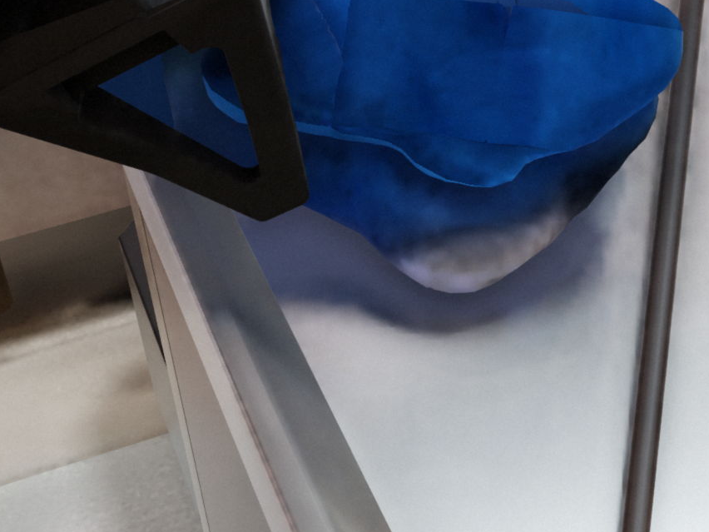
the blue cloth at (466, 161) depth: 29 cm.
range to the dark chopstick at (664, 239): 31 cm.
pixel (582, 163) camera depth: 31 cm.
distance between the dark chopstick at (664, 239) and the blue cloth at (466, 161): 6 cm.
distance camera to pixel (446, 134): 29 cm.
